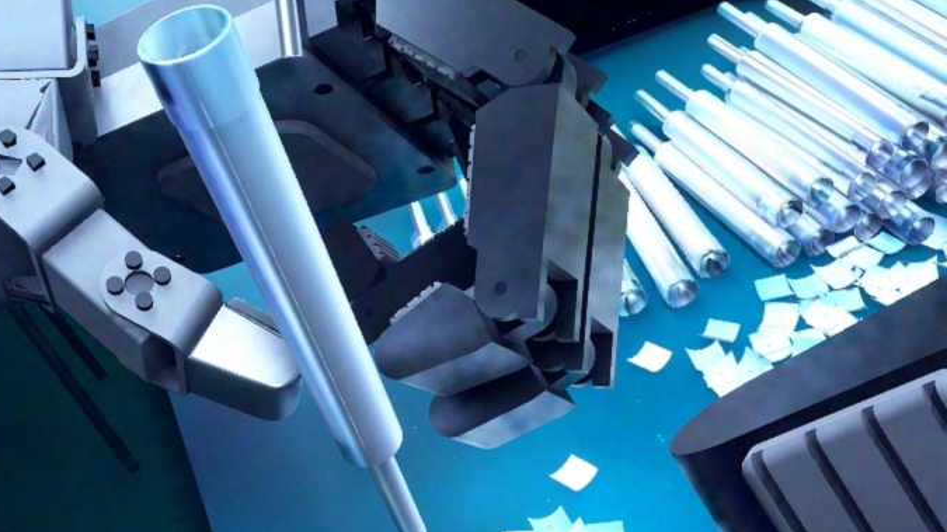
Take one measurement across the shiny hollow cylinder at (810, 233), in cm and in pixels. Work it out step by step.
Real span ≈ 2.0 cm
Endpoints: (797, 220), (826, 248)
Span in the image = √((826 − 797)² + (248 − 220)²) = 40 px
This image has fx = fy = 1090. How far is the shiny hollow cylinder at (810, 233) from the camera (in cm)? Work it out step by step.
Depth = focal length × real span ÷ span in the image = 1090 × 2.0 ÷ 40 = 54.5 cm
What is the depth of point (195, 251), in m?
0.362
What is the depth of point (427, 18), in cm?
25.0
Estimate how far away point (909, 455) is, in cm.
6.3
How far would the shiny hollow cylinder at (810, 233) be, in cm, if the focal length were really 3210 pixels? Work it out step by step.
Depth = focal length × real span ÷ span in the image = 3210 × 2.0 ÷ 40 = 160.5 cm
